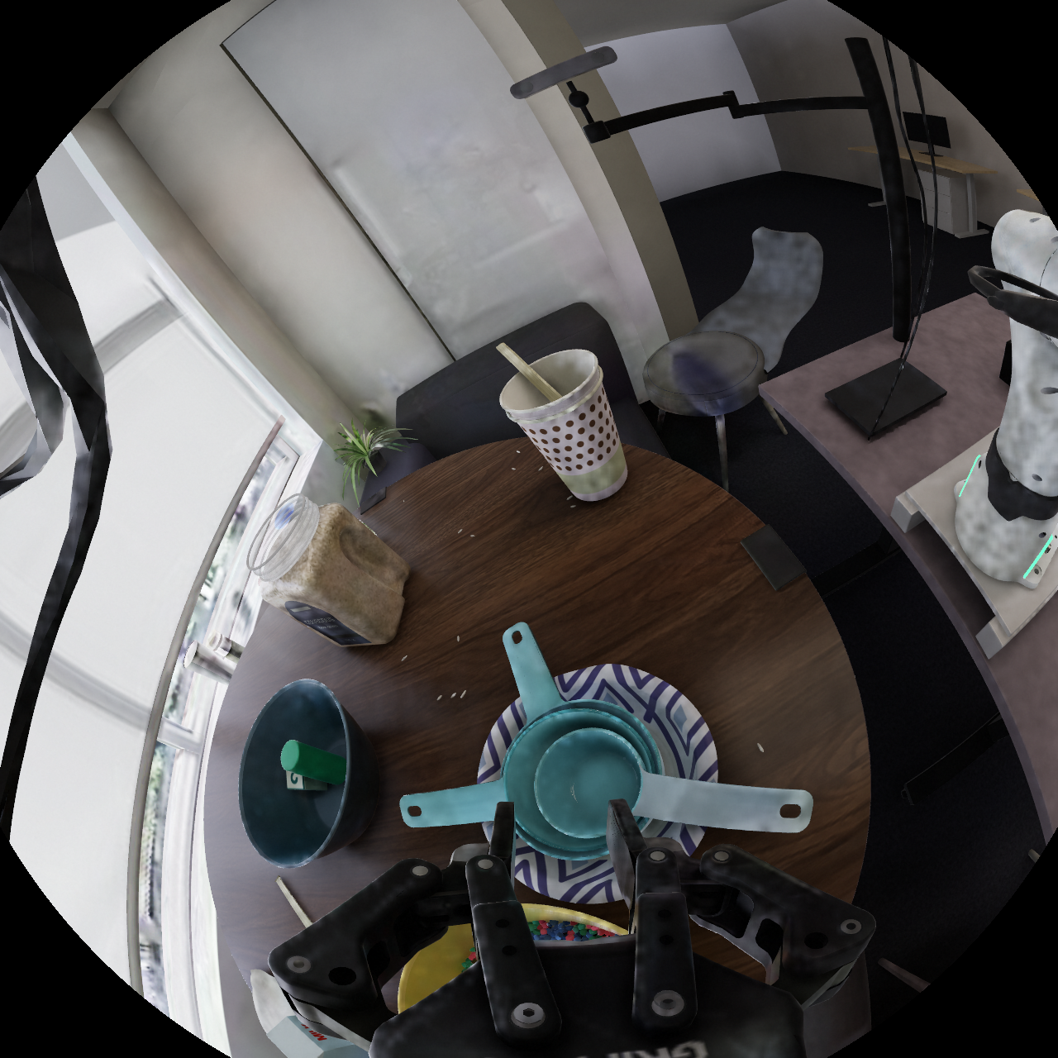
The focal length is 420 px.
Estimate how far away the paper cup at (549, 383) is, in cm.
33.3
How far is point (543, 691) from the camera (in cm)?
23.6
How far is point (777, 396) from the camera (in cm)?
68.2
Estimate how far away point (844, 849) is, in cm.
13.7
